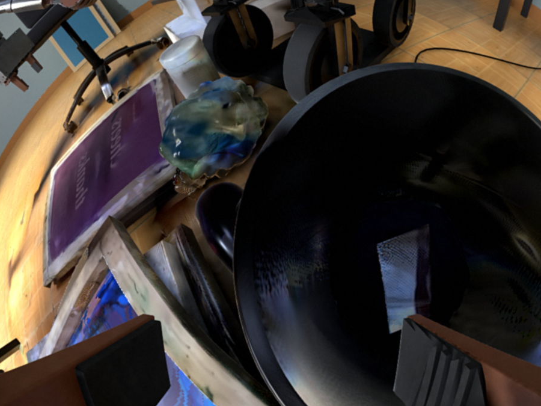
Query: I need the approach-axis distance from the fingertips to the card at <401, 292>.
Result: Approx. 9.9 cm.
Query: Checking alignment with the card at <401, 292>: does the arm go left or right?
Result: Right.
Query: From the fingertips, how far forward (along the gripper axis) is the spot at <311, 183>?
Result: Approx. 10.9 cm.
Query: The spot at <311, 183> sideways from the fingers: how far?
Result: Right 2.2 cm.
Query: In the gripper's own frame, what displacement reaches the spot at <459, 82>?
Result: Right 13.3 cm; up 14.6 cm; forward 5.5 cm.
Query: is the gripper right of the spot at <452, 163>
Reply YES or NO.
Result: NO.
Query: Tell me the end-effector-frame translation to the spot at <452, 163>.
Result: Right 16.8 cm; up 10.4 cm; forward 12.4 cm.
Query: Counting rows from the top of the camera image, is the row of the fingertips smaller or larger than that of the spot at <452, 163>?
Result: Larger.
